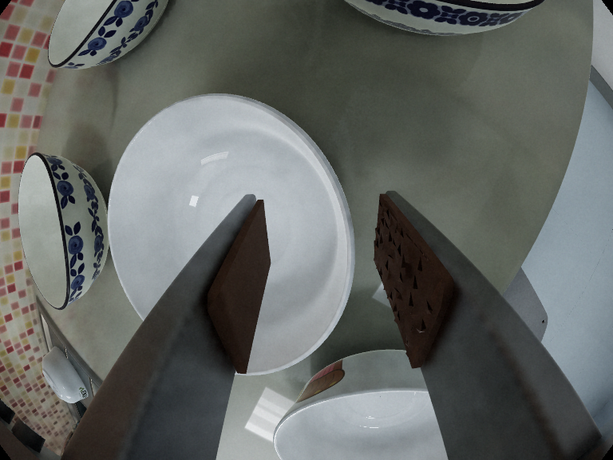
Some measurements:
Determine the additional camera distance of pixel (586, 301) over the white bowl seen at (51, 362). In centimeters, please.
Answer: around 44.2 cm
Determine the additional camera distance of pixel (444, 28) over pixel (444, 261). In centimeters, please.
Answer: around 4.4 cm
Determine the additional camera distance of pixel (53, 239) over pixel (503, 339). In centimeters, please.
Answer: around 17.9 cm
